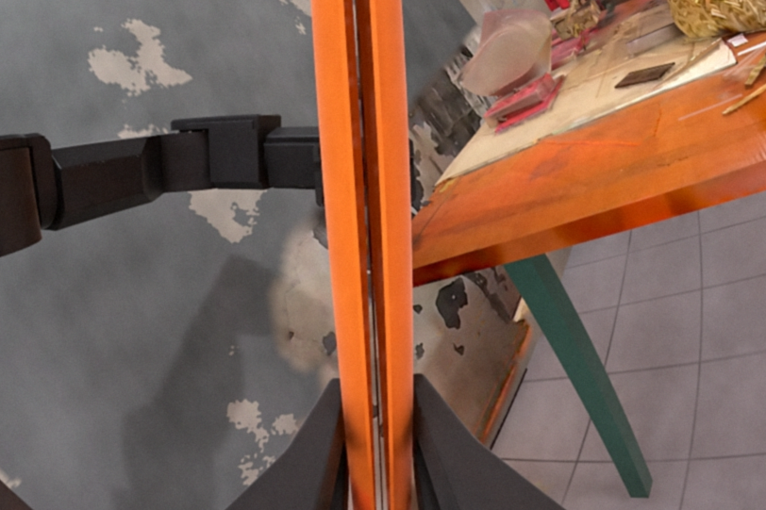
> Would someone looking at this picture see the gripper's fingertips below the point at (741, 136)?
yes
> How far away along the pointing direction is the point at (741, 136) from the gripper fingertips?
7.5 inches
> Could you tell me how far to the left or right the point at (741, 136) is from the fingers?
11.3 inches to the right
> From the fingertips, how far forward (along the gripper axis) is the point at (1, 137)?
9.5 inches
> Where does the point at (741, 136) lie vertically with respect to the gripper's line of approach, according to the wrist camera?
1.6 inches up
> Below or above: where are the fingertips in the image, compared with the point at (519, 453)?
above
